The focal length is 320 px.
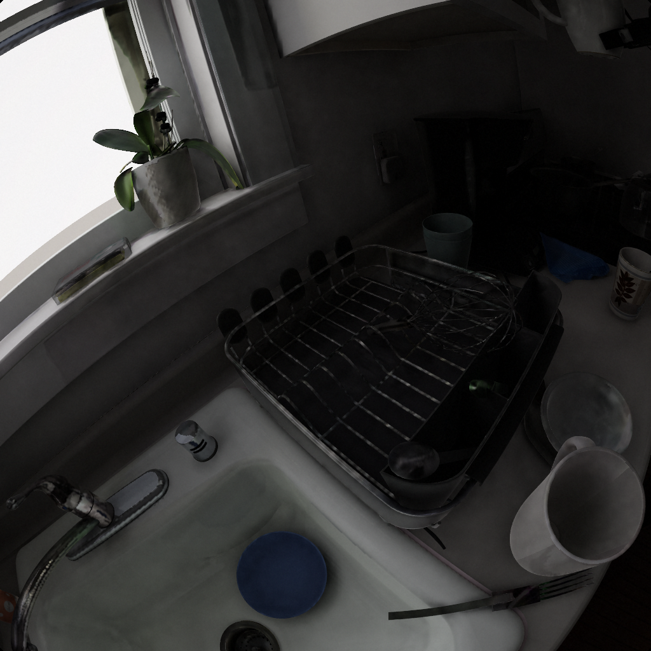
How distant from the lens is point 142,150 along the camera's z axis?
34.6 cm

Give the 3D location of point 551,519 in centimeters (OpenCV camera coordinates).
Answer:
(24.5, 21.0, 23.4)

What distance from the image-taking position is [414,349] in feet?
1.409

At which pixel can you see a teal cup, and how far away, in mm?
[460,230], 519 mm

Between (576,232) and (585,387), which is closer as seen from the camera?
(585,387)

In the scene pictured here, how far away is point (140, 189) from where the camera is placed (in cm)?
35.4

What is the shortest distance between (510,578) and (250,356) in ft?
1.595

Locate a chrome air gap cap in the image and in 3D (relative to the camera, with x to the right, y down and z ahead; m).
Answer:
(192, 432), at (-0.181, 0.146, 0.388)

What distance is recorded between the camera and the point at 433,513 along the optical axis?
0.200 metres

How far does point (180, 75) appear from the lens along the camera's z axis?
349mm

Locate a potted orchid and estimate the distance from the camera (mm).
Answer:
[163, 198], 363 mm

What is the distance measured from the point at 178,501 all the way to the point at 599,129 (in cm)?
176.7

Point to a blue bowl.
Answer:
(286, 562)

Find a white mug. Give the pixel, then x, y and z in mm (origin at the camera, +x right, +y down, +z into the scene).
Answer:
(543, 536), at (150, 145, 146)

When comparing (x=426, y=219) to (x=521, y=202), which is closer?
(x=426, y=219)

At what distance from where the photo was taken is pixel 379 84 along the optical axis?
52.6 cm

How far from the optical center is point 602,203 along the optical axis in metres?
0.800

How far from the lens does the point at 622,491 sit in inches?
5.86

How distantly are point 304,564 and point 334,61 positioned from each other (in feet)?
2.921

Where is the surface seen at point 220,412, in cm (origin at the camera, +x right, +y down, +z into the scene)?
(-16.7, 14.0, 47.3)

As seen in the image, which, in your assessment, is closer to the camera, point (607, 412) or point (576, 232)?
point (607, 412)

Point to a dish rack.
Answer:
(354, 388)

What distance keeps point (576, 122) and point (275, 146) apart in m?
1.350
